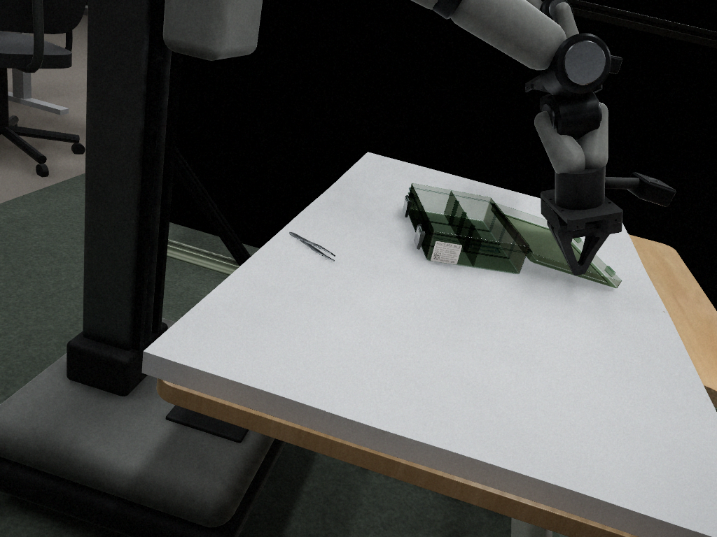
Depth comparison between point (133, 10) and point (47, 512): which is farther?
point (47, 512)
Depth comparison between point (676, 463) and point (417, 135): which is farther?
point (417, 135)
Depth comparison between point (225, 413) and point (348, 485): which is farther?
point (348, 485)
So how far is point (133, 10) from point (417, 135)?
about 122.9 cm
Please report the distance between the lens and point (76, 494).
about 105.7 cm
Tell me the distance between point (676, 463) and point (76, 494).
about 95.6 cm
